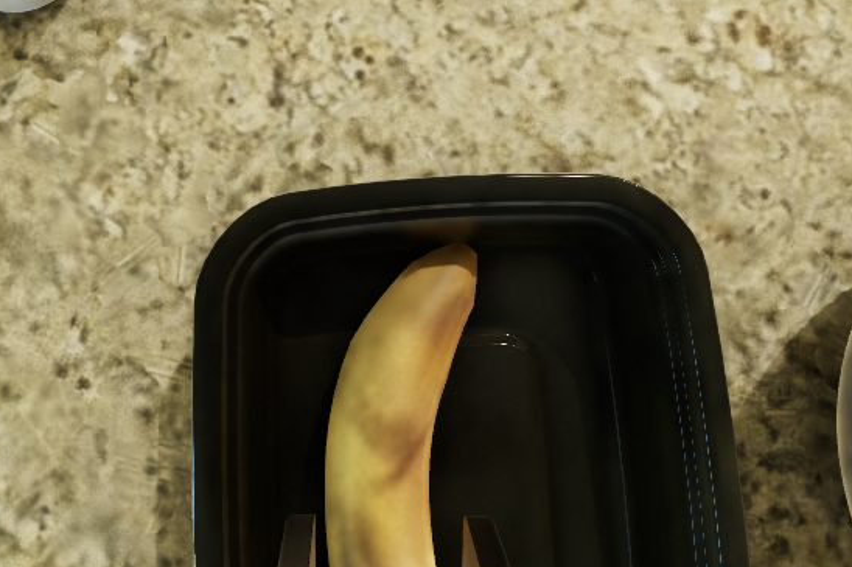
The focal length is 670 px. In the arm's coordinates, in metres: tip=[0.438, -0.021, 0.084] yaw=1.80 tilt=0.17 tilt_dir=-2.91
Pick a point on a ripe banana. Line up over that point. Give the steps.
Ripe banana: pixel (397, 556)
Where the gripper would land: (384, 511)
Error right in the image: about 0.004 m
Error up in the image: about -0.013 m
Image right, in the arm's axes = (cos(yaw), sin(yaw)) = (cos(1.80), sin(1.80)) = (-0.227, 0.974)
Image up, in the arm's axes = (-sin(yaw), cos(yaw)) = (-0.974, -0.227)
Move = error right * image right + error up * image up = 0.004 * (-0.227, 0.974) + (-0.013) * (-0.974, -0.227) = (0.012, 0.007) m
Target = tip + move = (0.438, -0.021) + (0.012, 0.007) = (0.450, -0.014) m
Length of the move = sqrt(0.012^2 + 0.007^2) = 0.014 m
Lined up before the move (within 0.02 m)? 0.014 < 0.02, so yes
